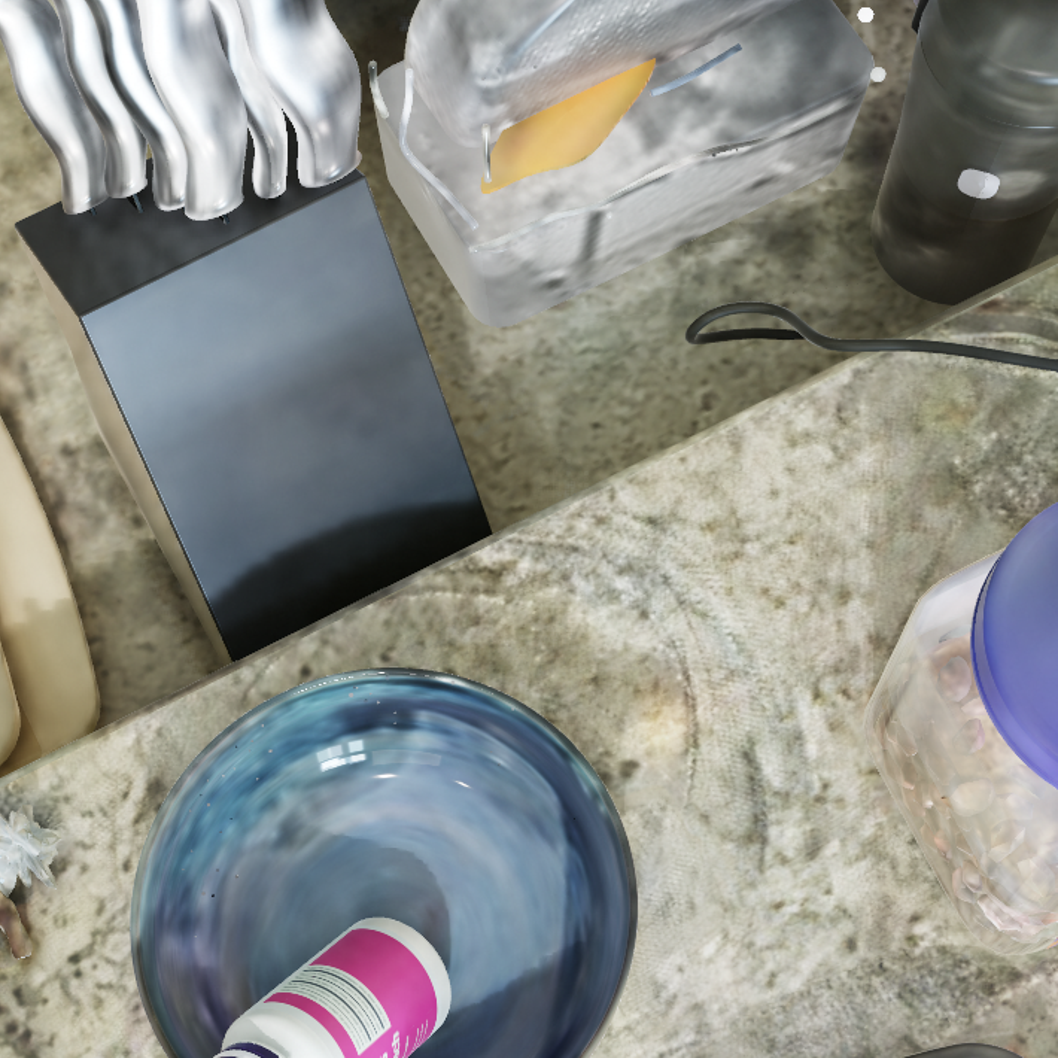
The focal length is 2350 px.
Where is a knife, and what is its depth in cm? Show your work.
Pixel: (277, 18)
Edge pixels: (255, 66), (336, 26)
Apparent size = √((336 − 255)² + (66 − 26)²) = 90 px
Real size ≈ 3.6 cm
Depth = focal length × real size ÷ apparent size = 2350 × 3.6 ÷ 90 = 94.0 cm
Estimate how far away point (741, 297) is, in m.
1.158
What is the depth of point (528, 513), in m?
1.121
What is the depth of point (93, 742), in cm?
97.2
